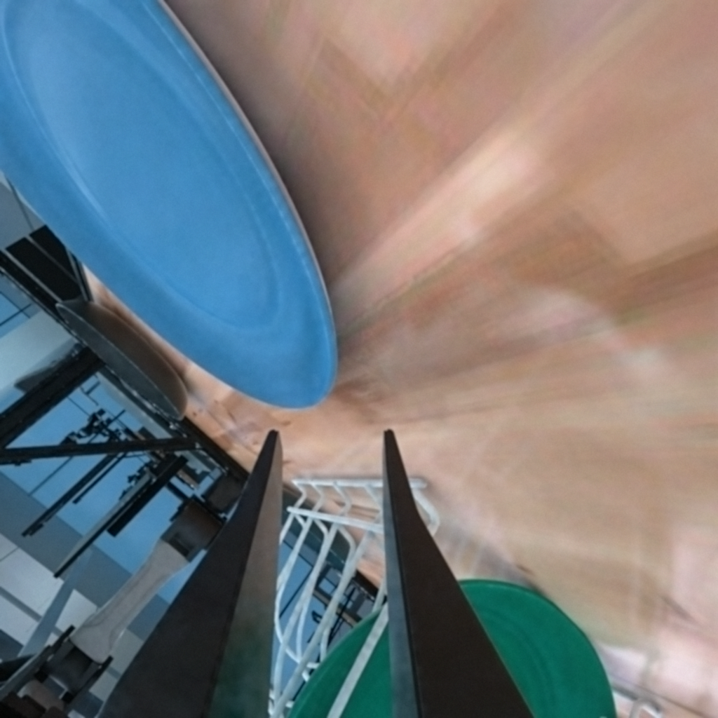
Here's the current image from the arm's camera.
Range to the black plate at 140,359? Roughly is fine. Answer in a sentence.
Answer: The distance between the lens and the black plate at 140,359 is 45 centimeters.
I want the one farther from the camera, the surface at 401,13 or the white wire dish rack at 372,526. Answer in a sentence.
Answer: Of the surface at 401,13 and the white wire dish rack at 372,526, the one farther from the camera is the white wire dish rack at 372,526.
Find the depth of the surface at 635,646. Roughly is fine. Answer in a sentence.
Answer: The surface at 635,646 is at a depth of 26 centimeters.
